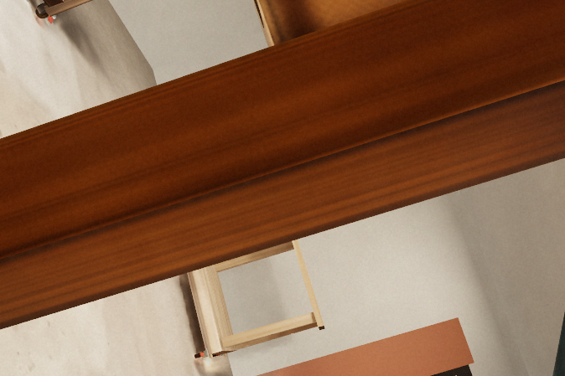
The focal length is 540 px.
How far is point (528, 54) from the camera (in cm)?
14.1
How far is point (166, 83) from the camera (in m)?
0.16
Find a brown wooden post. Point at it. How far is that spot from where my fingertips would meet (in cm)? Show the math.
Where the fingertips would meet: pixel (234, 360), depth ≈ 7.1 cm
Brown wooden post: pixel (330, 121), depth ≈ 14.6 cm
Ahead = object depth - fingertip depth = 14.6 - 7.1 = 7.5 cm
Right of the fingertips ≈ 2.4 cm
Down from the fingertips ≈ -5.0 cm
Distance = sqrt(ahead^2 + right^2 + down^2) = sqrt(7.5^2 + 2.4^2 + (-5.0)^2) = 9.3 cm
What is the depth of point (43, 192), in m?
0.16
